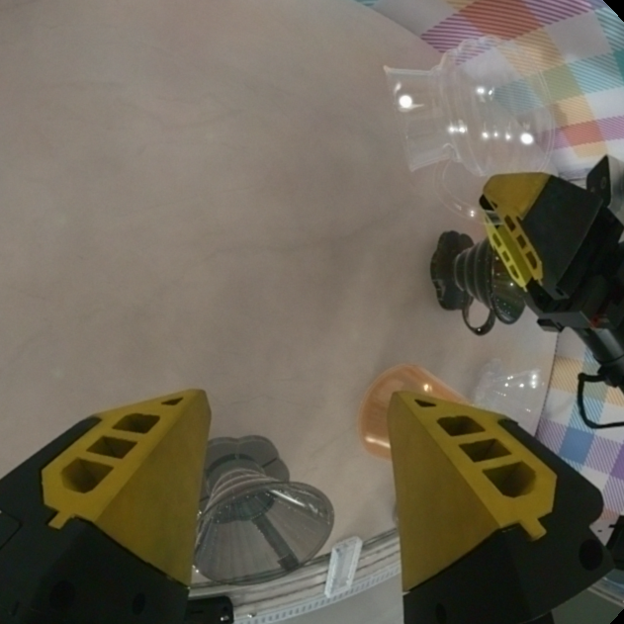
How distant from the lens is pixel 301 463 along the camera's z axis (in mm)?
265

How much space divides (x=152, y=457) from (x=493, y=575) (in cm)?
6.8

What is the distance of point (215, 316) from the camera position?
215 mm

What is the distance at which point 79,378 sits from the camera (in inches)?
6.68

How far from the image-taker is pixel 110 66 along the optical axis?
146 mm

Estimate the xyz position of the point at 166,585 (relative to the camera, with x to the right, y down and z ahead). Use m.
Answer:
(-0.034, 0.067, 0.047)

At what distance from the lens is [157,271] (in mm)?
192

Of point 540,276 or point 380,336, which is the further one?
point 380,336

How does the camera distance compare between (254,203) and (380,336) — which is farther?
(380,336)

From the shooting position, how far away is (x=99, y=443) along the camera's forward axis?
2.08 inches

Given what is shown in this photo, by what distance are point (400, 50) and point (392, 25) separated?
0.051 m

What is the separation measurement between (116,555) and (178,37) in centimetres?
31.8

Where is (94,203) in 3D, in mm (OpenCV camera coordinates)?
(-149, -76, 164)

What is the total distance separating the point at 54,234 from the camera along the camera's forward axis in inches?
5.99

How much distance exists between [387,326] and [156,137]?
10.30 inches

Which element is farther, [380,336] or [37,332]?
[380,336]

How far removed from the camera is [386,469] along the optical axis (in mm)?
324
